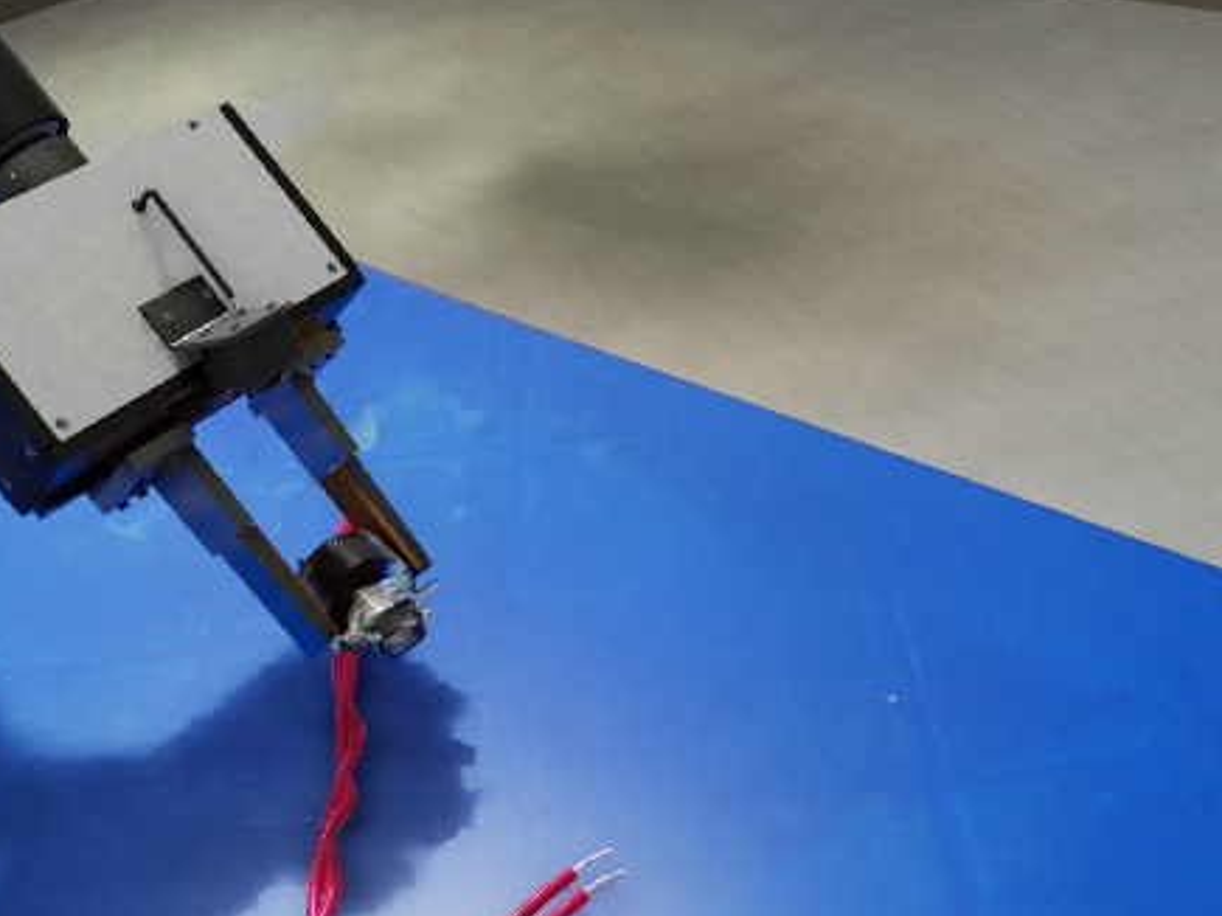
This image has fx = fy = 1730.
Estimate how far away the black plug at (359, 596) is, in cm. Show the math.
Physical size ~ 4.8 cm
Endpoints: (306, 558), (421, 640)
Apparent size = sqrt((421 - 306)**2 + (640 - 558)**2) = 141 px
Depth = focal length * physical size / apparent size = 1730 * 4.8 / 141 = 58.9 cm
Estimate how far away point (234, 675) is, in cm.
65.4
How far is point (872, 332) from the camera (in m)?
2.38
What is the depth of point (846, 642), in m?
0.63
